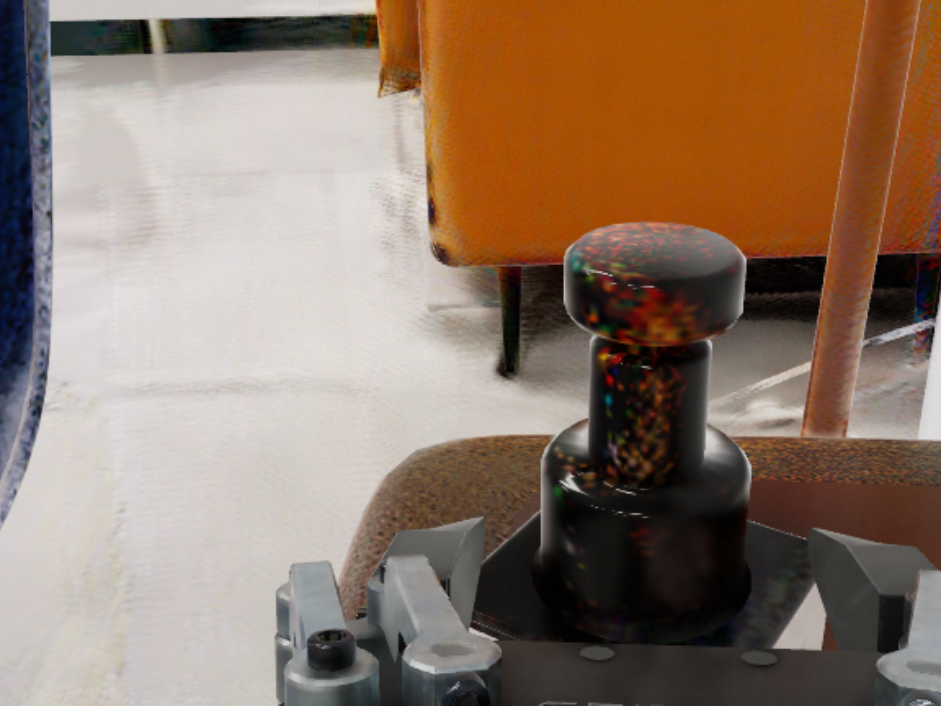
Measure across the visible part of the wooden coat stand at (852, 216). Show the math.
Actual span ~ 3.1 cm
Opposite edges: (834, 213), (883, 221)
Apparent span = sqrt((883 - 834)**2 + (221 - 213)**2) = 50 px
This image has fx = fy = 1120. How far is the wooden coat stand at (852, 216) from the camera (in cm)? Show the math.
Depth = focal length * actual span / apparent span = 1120 * 3.1 / 50 = 69.4 cm
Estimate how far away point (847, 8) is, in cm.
123.9
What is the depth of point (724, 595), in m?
0.229
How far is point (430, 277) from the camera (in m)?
1.657
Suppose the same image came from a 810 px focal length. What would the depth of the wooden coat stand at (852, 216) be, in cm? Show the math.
Depth = focal length * actual span / apparent span = 810 * 3.1 / 50 = 50.2 cm
